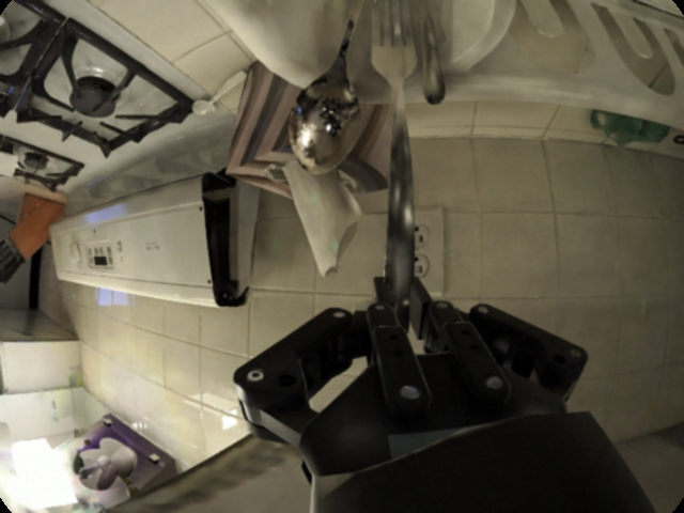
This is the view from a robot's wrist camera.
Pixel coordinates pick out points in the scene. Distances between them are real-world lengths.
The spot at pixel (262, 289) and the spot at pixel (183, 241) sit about 14.2 centimeters from each other.
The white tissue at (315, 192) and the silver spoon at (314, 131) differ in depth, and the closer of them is the silver spoon.
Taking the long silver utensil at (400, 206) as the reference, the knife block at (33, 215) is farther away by 39.6 centimeters.
